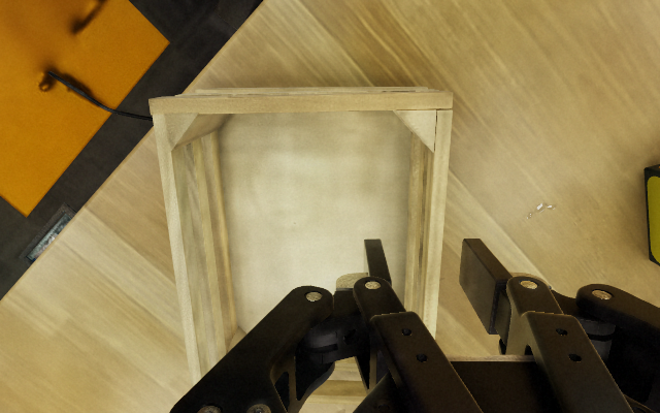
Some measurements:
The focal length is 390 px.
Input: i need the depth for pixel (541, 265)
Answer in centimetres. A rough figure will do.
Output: 22
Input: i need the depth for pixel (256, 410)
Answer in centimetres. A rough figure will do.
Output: 8
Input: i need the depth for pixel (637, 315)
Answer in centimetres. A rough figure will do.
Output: 10
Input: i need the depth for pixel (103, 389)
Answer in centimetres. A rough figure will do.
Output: 26
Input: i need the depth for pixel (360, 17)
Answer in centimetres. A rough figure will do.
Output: 18
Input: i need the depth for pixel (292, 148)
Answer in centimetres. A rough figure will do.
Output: 20
